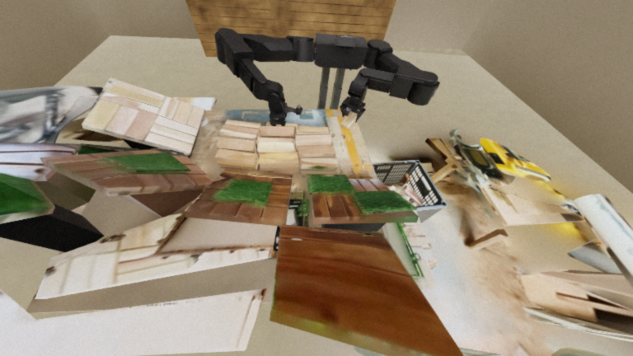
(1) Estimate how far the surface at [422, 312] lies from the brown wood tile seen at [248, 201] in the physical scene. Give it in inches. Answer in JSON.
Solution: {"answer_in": 18.8}
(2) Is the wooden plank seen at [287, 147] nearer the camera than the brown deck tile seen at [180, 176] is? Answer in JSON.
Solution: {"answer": false}
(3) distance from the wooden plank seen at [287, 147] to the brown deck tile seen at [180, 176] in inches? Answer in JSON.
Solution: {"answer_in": 14.9}
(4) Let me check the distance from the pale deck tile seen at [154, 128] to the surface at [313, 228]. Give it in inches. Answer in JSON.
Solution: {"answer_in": 30.0}
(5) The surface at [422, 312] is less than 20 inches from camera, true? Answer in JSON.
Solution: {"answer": true}
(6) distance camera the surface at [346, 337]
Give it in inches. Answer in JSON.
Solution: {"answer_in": 10.2}
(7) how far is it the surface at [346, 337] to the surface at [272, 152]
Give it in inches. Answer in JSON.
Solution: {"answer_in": 25.1}
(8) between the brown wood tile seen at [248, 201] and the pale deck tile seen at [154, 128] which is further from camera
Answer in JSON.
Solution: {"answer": "pale deck tile"}
